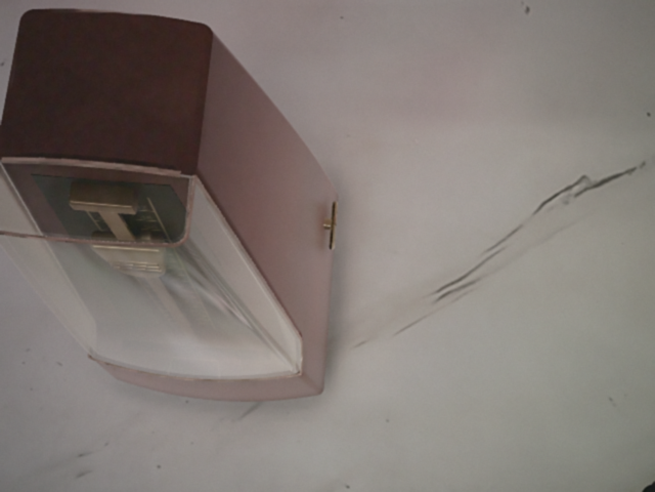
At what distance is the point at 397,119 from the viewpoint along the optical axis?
336mm

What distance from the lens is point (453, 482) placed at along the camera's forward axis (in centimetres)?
30.2

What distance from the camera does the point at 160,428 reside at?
304 mm

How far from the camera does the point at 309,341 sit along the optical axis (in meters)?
0.257

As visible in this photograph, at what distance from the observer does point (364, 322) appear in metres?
0.316

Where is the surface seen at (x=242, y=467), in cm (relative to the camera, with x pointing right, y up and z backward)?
(-3.7, -9.6, -30.1)

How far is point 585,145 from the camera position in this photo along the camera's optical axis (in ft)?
1.102

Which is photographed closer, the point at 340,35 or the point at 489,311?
the point at 489,311

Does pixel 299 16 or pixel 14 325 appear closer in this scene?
pixel 14 325

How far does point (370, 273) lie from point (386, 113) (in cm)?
7.9

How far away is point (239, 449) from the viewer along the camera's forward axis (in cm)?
30.3

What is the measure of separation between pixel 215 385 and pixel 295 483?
74 millimetres

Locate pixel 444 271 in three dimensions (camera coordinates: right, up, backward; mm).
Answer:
(54, -12, -321)

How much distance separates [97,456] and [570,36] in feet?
0.984

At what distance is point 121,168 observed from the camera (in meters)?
0.119

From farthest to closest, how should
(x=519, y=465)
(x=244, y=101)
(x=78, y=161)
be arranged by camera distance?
(x=519, y=465), (x=244, y=101), (x=78, y=161)

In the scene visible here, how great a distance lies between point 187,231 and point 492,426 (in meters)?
0.227

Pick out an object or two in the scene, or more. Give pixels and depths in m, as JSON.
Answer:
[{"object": "brown metronome", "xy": [147, 113], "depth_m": 0.123}]
